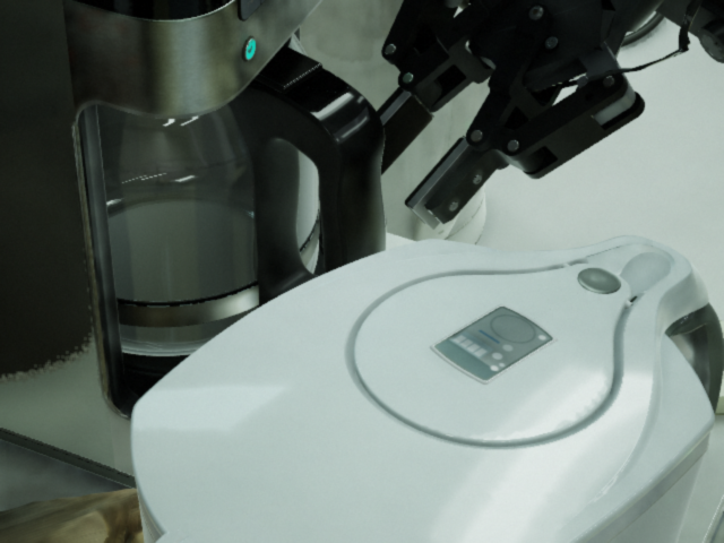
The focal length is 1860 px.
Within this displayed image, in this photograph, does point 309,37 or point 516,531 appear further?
point 309,37

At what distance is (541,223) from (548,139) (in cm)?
47.4

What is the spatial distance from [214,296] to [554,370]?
312mm

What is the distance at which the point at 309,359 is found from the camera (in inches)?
22.58

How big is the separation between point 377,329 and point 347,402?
3.6 centimetres

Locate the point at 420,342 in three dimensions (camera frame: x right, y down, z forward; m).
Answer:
(0.018, 0.022, 0.579)

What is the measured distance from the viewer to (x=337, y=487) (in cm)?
53.3

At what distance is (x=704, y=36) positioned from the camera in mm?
859

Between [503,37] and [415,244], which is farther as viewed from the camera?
[503,37]

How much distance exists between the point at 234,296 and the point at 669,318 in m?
0.294

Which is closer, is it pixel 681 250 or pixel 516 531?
pixel 516 531

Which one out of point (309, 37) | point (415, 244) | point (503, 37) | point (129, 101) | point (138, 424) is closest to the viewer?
point (138, 424)

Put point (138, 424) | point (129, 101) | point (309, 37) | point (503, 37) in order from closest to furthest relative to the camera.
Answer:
point (138, 424) → point (129, 101) → point (503, 37) → point (309, 37)

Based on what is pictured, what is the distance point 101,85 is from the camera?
0.732 metres

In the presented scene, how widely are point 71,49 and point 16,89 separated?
41 millimetres

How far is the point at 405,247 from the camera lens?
634 mm

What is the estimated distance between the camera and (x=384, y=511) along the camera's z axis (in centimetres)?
52.6

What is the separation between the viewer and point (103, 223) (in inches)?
31.41

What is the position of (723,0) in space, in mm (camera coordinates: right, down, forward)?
(165, -124, 849)

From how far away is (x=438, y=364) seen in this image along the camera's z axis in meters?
0.571

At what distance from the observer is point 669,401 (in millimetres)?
578

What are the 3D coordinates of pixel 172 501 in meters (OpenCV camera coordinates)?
(-0.055, 0.066, 0.535)

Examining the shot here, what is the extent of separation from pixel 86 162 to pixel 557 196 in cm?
57.0
